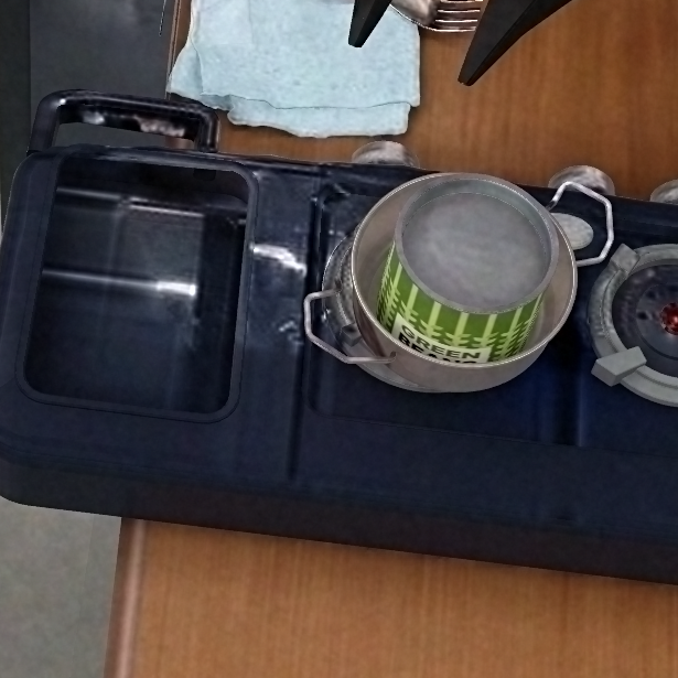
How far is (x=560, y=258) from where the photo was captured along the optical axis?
2.811ft

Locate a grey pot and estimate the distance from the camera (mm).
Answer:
(364, 299), 828 mm

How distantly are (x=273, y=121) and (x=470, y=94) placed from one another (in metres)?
0.095

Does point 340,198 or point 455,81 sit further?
point 455,81

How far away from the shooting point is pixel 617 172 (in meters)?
0.976

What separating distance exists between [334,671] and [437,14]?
336mm

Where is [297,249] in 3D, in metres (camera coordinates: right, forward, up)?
(-0.017, 0.879, 0.037)

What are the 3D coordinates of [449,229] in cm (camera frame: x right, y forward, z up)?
(4.3, 82.9, 4.2)

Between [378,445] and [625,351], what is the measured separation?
0.111m

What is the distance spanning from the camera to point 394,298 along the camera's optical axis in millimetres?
828

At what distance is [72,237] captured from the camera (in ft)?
2.959

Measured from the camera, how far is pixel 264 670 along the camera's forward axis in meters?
0.834

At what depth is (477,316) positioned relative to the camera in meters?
0.804

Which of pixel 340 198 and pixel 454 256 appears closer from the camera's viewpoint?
pixel 454 256

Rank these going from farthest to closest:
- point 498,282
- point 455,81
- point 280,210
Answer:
point 455,81
point 280,210
point 498,282

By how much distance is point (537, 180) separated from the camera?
0.968m

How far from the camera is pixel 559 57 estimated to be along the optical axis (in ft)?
3.299

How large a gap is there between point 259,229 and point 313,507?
4.83 inches
